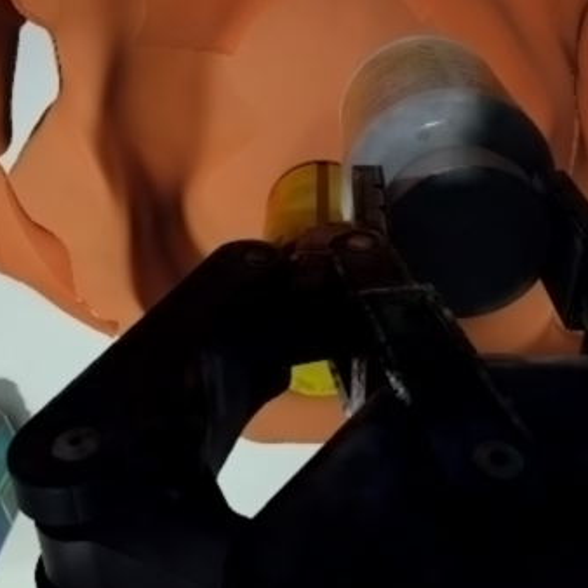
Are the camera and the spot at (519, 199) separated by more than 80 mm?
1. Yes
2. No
1.
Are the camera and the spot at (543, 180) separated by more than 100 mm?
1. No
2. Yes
2.
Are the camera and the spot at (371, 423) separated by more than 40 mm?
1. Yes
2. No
1.
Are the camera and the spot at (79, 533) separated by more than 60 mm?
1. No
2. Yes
2.
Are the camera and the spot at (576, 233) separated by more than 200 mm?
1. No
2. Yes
1.
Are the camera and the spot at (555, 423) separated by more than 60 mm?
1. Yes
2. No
1.
